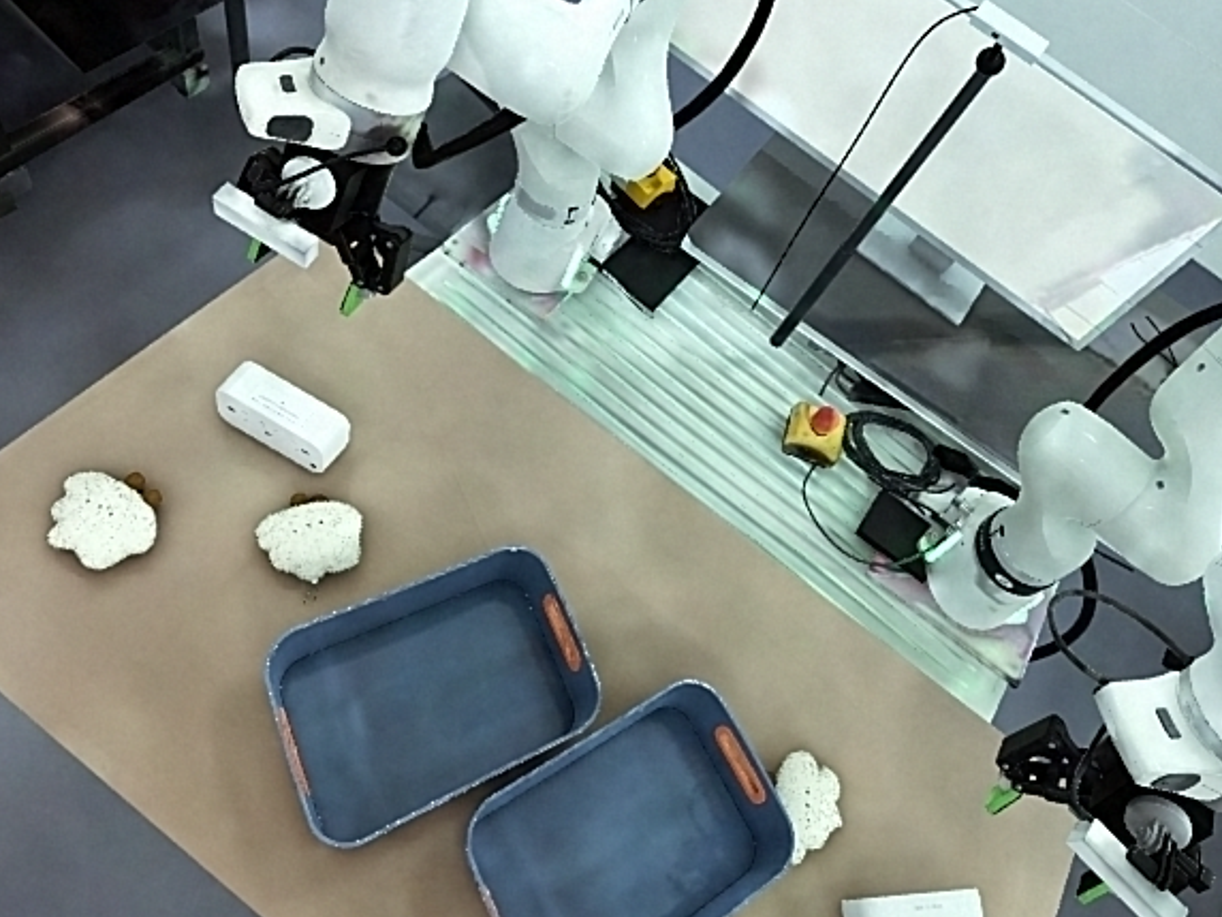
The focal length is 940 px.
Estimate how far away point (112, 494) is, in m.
0.953
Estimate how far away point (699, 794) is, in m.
0.994
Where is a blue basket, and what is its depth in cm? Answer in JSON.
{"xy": [541, 856], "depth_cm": 91.9}
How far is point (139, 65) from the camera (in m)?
2.181
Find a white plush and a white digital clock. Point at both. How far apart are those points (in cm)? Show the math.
White plush: pixel (107, 537), depth ≈ 93.1 cm
White digital clock: pixel (257, 398), depth ≈ 101.3 cm
Gap in the image plane ≈ 17.0 cm
Depth gap = 101.3 - 93.1 = 8.2 cm
Straight-line distance = √(gap in the image plane² + depth gap²) = √(17.0² + 8.2²) = 18.9 cm
